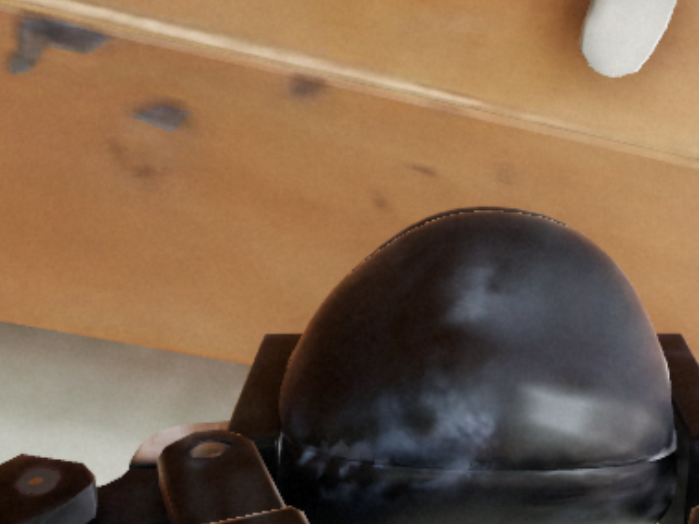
The real-world distance between the metal utensil at pixel (609,43) and point (589,166) is approximately 3.3 centimeters.
Relative to the camera, the metal utensil at pixel (609,43) sits at a depth of 18.2 centimeters.
A straight line from point (572,301) to point (646,436) would be 2.0 centimeters long.
When point (572,301) and point (589,166) are compared by camera distance, the farther is point (589,166).
